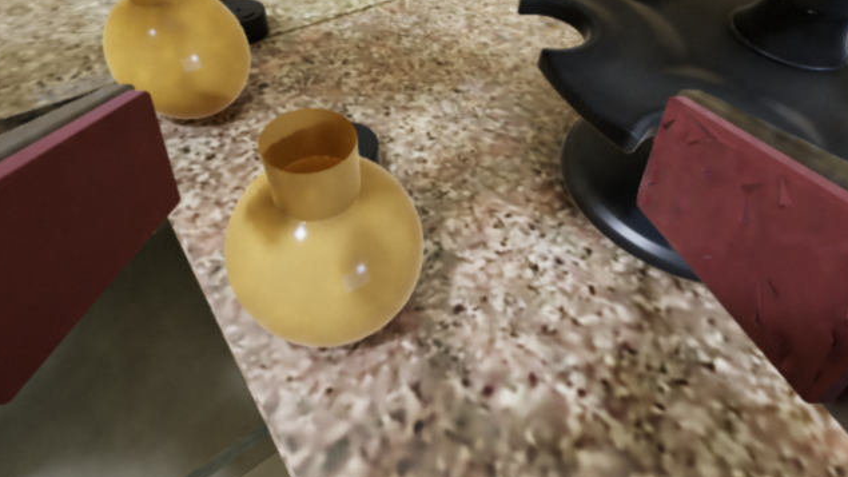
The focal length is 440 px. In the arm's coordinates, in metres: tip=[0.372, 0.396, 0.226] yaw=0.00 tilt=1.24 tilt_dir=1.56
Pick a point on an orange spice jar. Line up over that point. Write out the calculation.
Orange spice jar: pixel (190, 28)
Going straight down, the gripper lands at: (397, 396)
Error right in the image ≈ -0.118 m
Error up in the image ≈ 0.175 m
Image right, in the arm's axes = (cos(yaw), sin(yaw)) = (cos(0.00), sin(0.00)) = (1.000, 0.000)
Image up, in the arm's axes = (-sin(yaw), cos(yaw)) = (0.000, 1.000)
Move = error right × image right + error up × image up = -0.118 × (1.000, 0.000) + 0.175 × (0.000, 1.000) = (-0.118, 0.175) m
Target = tip + move = (0.372, 0.396) + (-0.118, 0.175) = (0.254, 0.571) m
Distance to move = √((-0.118)² + 0.175²) = 0.211 m
Already lined up (within 0.02 m)? 0.211 ≥ 0.02, so no
